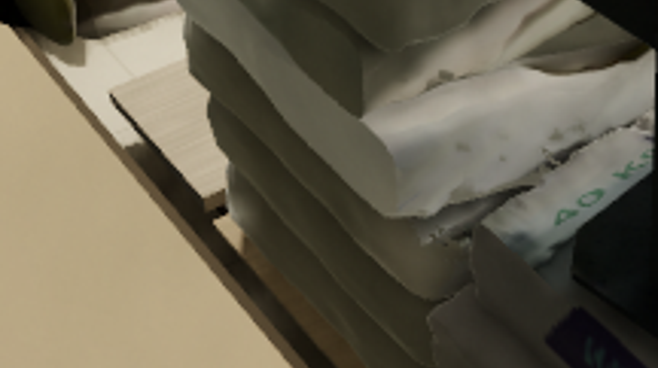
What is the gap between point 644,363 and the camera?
1.136 meters

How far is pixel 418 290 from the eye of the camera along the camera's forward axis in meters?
1.393

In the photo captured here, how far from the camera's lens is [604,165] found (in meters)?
1.302

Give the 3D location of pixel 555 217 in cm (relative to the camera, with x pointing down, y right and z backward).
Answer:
(3.0, 20.5, -127.1)

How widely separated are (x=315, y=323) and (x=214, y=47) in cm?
36.9

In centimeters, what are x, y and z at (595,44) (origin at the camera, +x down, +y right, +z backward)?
(-13.6, 25.8, -136.1)

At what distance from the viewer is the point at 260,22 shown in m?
1.446

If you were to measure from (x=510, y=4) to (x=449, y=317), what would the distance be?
29.8 cm

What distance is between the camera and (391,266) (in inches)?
55.51

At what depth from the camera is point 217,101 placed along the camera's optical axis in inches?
68.74

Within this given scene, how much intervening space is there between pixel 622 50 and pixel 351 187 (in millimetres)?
296

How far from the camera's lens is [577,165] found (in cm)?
131.3

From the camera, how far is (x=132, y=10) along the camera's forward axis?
2446 mm

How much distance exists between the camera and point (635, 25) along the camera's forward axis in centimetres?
107.0

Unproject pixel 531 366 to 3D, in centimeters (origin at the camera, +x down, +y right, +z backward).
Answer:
(16.5, 18.3, -126.7)
